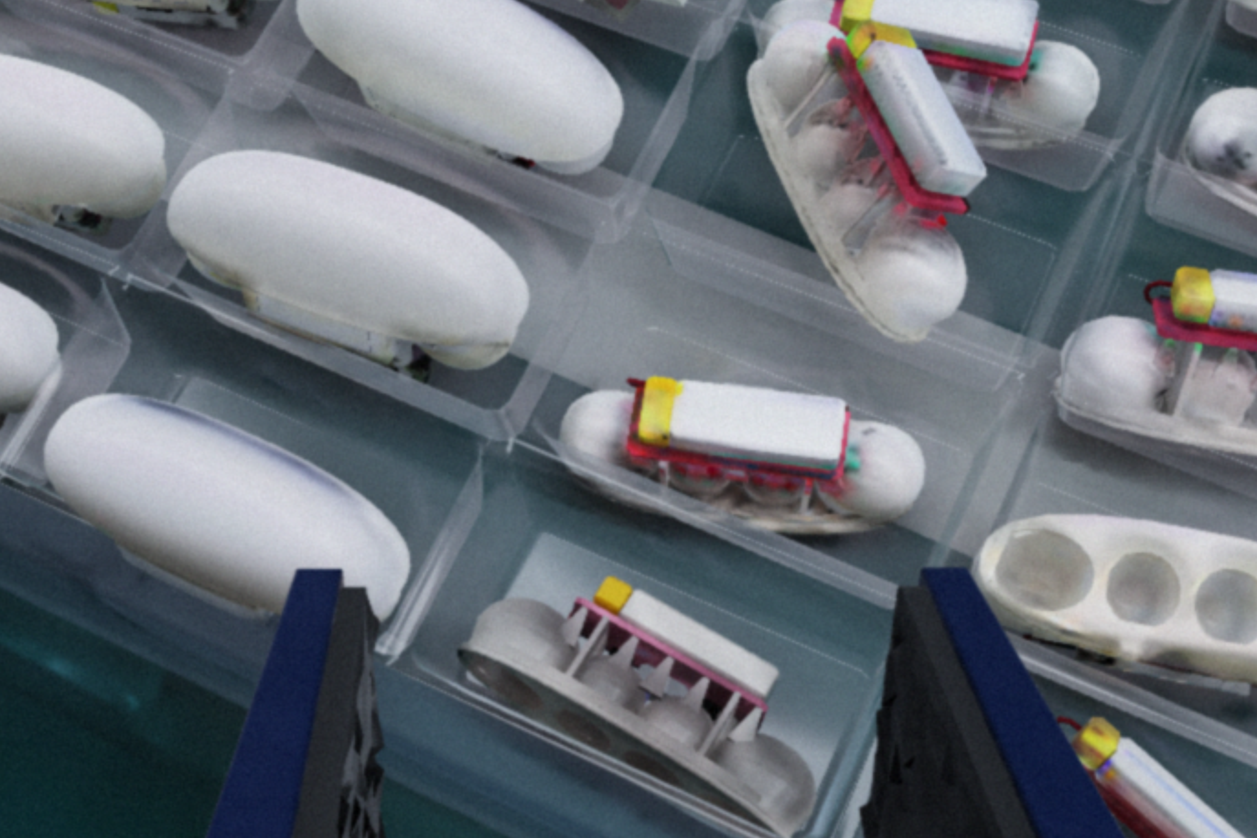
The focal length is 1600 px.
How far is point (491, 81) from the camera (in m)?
0.259
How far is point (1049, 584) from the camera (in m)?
0.247
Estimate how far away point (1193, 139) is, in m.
0.273
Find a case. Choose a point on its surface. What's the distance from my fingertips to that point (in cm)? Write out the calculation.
Where the fingertips would meet: pixel (627, 711), depth ≈ 13.3 cm
Case: pixel (330, 262), depth ≈ 25.0 cm
Forward = object depth - fingertip depth = 25.0 - 13.3 = 11.7 cm
Right of the fingertips ≈ -3.8 cm
Down from the fingertips ≈ -5.7 cm
Total distance = √(forward² + right² + down²) = √(11.7² + (-3.8)² + (-5.7)²) = 13.6 cm
